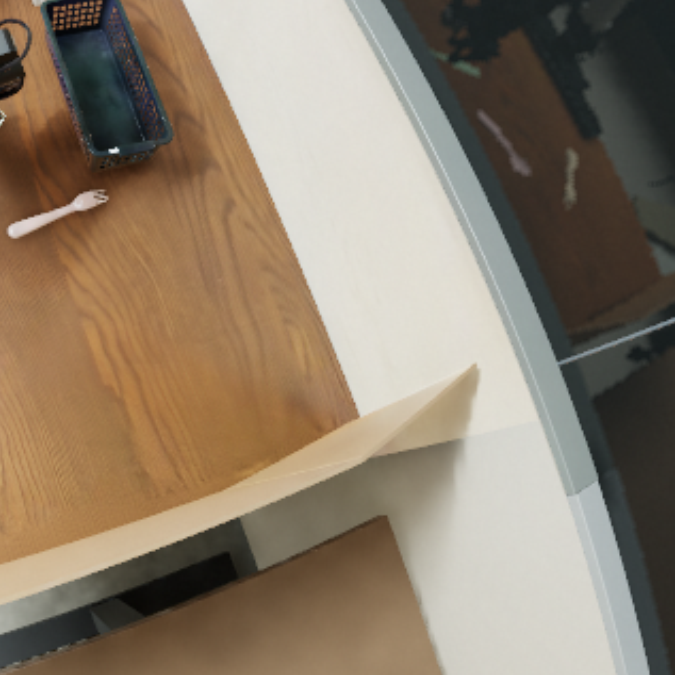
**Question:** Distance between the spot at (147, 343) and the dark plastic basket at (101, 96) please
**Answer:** Roughly 404 mm.

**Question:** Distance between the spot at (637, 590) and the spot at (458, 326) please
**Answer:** Roughly 375 mm.

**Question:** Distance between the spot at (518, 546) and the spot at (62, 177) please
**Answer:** Roughly 809 mm.

